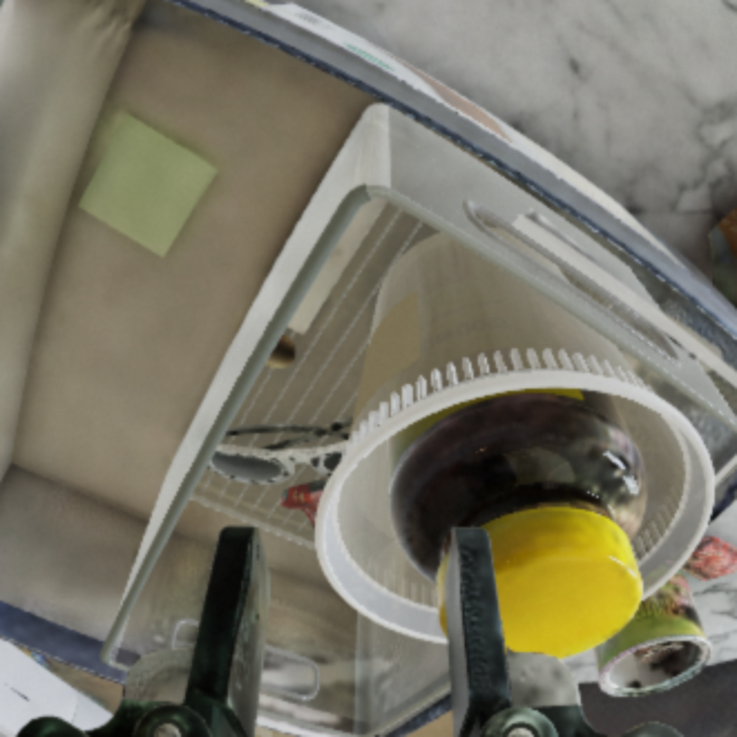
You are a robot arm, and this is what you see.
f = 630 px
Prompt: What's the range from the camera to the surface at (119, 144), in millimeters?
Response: About 244 mm

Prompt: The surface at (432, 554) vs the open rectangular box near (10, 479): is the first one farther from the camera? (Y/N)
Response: N

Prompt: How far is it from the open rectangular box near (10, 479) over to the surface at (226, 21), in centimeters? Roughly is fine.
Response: About 33 cm

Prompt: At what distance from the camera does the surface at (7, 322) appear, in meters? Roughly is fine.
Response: About 0.25 m

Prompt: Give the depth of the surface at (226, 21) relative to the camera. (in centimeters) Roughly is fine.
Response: About 12 cm

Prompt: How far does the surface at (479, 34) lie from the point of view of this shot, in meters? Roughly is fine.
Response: About 0.22 m

